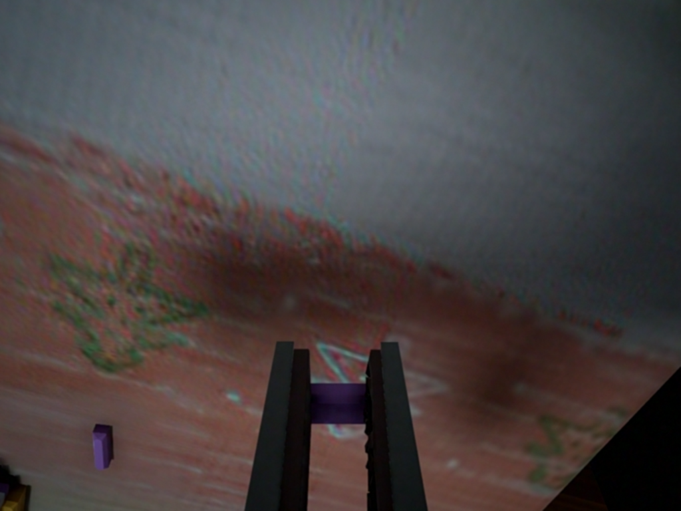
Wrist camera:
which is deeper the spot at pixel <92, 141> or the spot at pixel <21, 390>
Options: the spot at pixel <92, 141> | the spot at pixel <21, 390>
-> the spot at pixel <21, 390>
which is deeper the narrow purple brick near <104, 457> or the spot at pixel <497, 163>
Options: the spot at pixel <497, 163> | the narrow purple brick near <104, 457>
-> the narrow purple brick near <104, 457>
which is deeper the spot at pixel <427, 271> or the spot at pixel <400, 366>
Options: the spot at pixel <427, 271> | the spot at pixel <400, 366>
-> the spot at pixel <427, 271>
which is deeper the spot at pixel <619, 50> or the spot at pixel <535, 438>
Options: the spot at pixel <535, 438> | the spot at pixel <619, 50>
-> the spot at pixel <535, 438>
